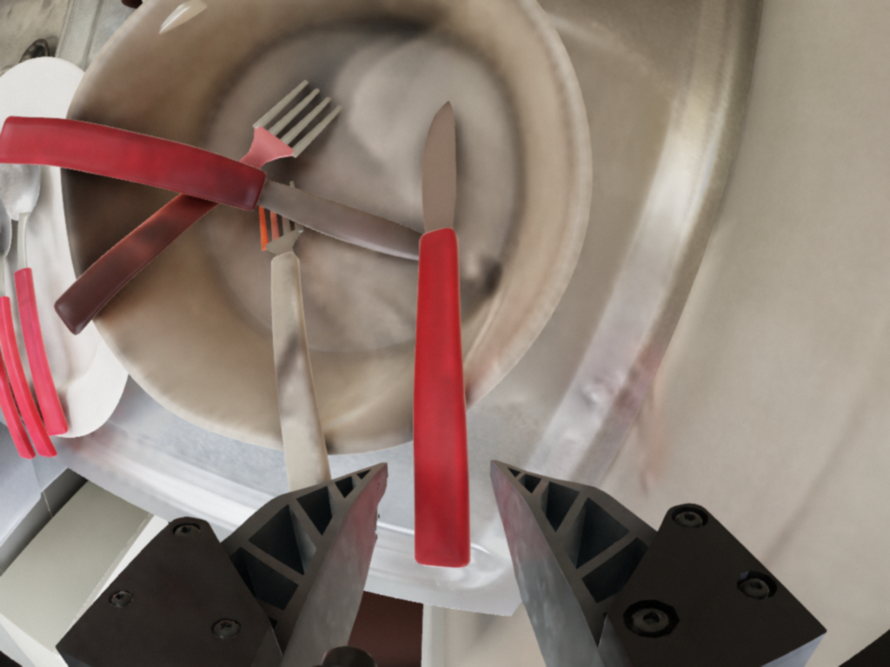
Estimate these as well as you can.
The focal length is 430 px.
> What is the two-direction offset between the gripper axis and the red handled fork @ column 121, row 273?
Left by 0.108 metres; up by 0.057 metres
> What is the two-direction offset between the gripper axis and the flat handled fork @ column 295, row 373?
Left by 0.046 metres; up by 0.022 metres
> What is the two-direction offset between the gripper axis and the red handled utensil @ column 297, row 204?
Left by 0.052 metres; up by 0.079 metres
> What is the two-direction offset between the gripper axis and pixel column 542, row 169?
Right by 0.037 metres; up by 0.090 metres
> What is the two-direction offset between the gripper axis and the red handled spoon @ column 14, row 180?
Left by 0.269 metres; up by 0.126 metres
